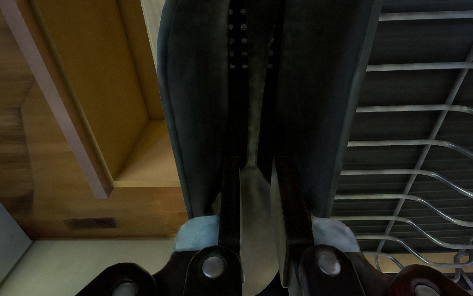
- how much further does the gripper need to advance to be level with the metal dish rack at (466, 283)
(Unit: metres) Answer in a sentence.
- The gripper's remaining advance to be level with the metal dish rack at (466, 283) is 0.074 metres.
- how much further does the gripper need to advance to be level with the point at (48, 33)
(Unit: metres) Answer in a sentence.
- The gripper's remaining advance to be level with the point at (48, 33) is 0.200 metres.
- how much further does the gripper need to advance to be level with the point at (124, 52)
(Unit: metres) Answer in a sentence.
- The gripper's remaining advance to be level with the point at (124, 52) is 0.355 metres.
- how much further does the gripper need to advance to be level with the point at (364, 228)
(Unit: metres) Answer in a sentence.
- The gripper's remaining advance to be level with the point at (364, 228) is 0.107 metres.
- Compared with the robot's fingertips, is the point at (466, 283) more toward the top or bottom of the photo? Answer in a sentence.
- The point at (466, 283) is nearer the bottom of the photo than the robot's fingertips.
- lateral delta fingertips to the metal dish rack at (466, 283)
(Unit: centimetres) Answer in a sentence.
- The lateral shift required before the jaws line up with the metal dish rack at (466, 283) is 24.5 centimetres right.
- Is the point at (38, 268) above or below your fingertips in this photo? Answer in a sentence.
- The point at (38, 268) appears below the fingertips in the photo.
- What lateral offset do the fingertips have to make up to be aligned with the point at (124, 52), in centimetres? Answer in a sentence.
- Measured left/right from the fingertips, the point at (124, 52) sits 18.7 centimetres left.
